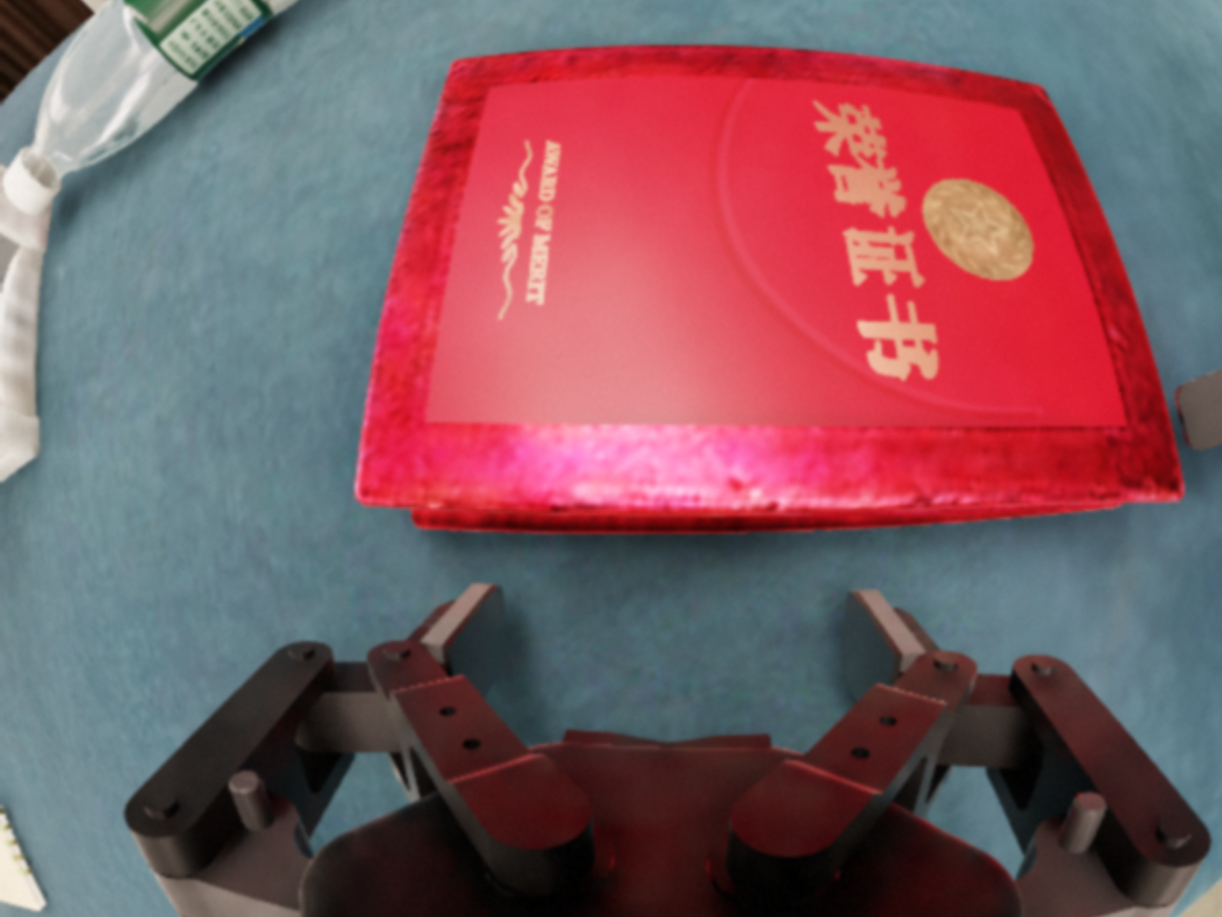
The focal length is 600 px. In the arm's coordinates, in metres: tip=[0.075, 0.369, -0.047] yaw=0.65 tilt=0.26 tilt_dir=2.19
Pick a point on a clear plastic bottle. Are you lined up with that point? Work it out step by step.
Clear plastic bottle: at (102, 104)
Where the gripper would land: (674, 612)
Error right in the picture: about -0.243 m
Error up in the picture: about 0.177 m
Picture right, in the arm's axes = (cos(yaw), sin(yaw)) = (cos(0.65), sin(0.65)) = (0.796, 0.605)
Picture up, in the arm's axes = (-sin(yaw), cos(yaw)) = (-0.605, 0.796)
Move = error right * picture right + error up * picture up = -0.243 * (0.796, 0.605) + 0.177 * (-0.605, 0.796) = (-0.301, -0.006) m
New position = tip + move = (0.075, 0.369) + (-0.301, -0.006) = (-0.226, 0.363) m
Distance to move = sqrt((-0.301)^2 + (-0.006)^2) = 0.301 m
Lined up (within 0.02 m)? 0.301 >= 0.02, so no
